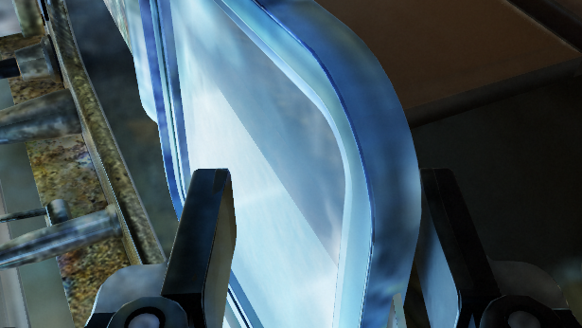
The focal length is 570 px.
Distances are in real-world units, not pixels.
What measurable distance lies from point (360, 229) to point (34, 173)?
39.46 inches

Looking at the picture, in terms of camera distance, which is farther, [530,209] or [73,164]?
[73,164]

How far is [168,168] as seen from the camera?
0.969 feet

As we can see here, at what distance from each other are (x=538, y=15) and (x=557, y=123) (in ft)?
0.357

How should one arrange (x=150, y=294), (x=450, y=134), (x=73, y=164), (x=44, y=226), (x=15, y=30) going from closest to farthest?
(x=150, y=294)
(x=450, y=134)
(x=44, y=226)
(x=73, y=164)
(x=15, y=30)

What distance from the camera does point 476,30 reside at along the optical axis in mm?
294

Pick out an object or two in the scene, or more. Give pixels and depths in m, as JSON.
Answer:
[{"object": "metal soap dispenser", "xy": [44, 122], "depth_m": 1.007}, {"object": "sink faucet", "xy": [32, 248], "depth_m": 0.802}]

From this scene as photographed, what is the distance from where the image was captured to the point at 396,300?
12.3 cm

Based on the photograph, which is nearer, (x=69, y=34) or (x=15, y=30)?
(x=69, y=34)

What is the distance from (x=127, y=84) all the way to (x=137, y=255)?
0.377 metres

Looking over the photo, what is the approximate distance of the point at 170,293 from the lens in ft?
0.307

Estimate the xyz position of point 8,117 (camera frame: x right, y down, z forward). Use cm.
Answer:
(-48.3, -8.0, 99.3)

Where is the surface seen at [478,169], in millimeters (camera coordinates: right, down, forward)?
(79, 2, 239)

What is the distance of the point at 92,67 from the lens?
40.61 inches

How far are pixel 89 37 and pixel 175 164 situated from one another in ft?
2.786

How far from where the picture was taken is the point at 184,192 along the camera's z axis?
11.46 inches

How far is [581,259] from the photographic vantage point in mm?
215

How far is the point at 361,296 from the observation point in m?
0.129
